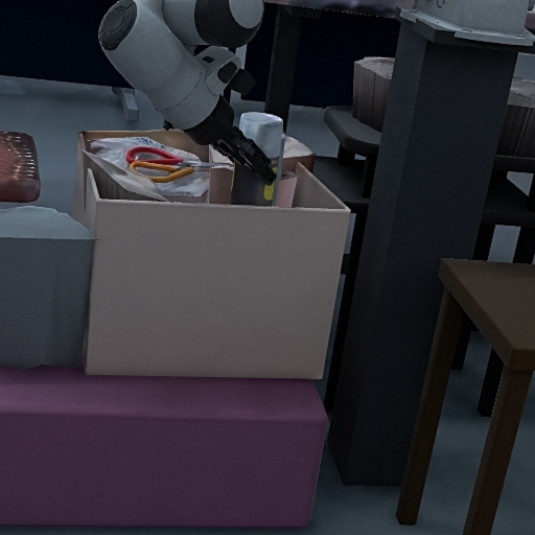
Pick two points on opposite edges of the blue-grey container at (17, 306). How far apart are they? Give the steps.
Actual span ≈ 24.1 cm
Opposite edges: (23, 206), (46, 365)
Span in the image = √((46 - 23)² + (365 - 206)²) = 161 px
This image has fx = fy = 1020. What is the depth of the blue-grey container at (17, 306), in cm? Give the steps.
Depth = focal length × actual span / span in the image = 1020 × 24.1 / 161 = 152.7 cm
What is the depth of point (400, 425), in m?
1.704
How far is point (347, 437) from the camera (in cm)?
172.7
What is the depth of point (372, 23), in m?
2.378
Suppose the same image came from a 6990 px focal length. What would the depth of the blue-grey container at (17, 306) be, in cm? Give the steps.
Depth = focal length × actual span / span in the image = 6990 × 24.1 / 161 = 1046.3 cm
